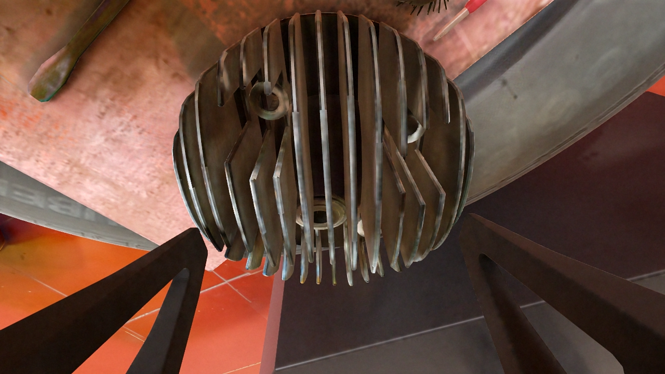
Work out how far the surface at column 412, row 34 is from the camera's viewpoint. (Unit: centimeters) 12.8
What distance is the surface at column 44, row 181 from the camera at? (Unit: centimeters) 16.4
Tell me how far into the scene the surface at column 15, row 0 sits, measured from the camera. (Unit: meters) 0.115
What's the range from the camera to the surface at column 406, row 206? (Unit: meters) 0.123
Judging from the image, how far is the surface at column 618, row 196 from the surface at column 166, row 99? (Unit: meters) 0.366
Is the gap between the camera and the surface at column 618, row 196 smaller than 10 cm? No
